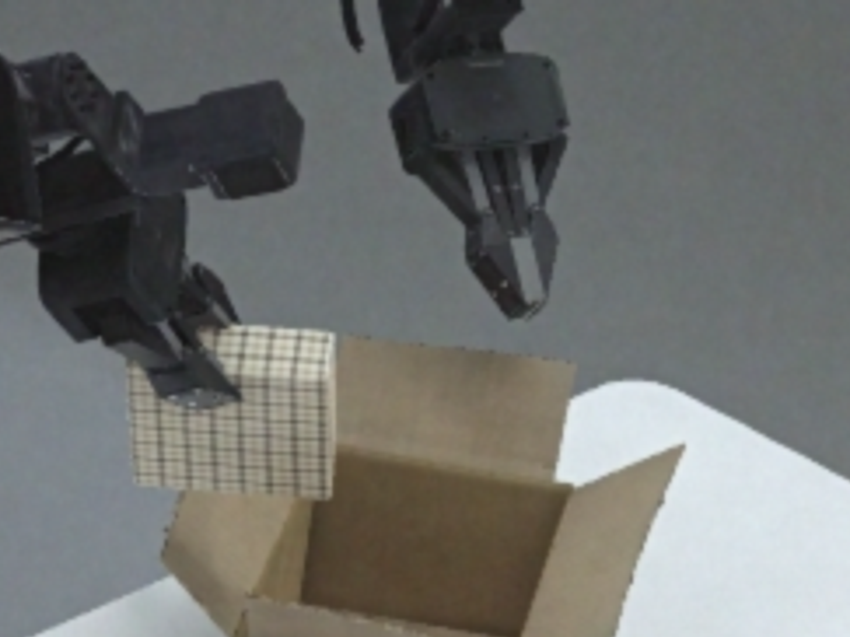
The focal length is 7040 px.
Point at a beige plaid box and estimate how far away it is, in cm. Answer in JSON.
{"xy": [201, 449], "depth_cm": 354.0}
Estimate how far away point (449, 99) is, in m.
3.77
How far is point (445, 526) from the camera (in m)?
3.80
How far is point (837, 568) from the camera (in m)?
3.94
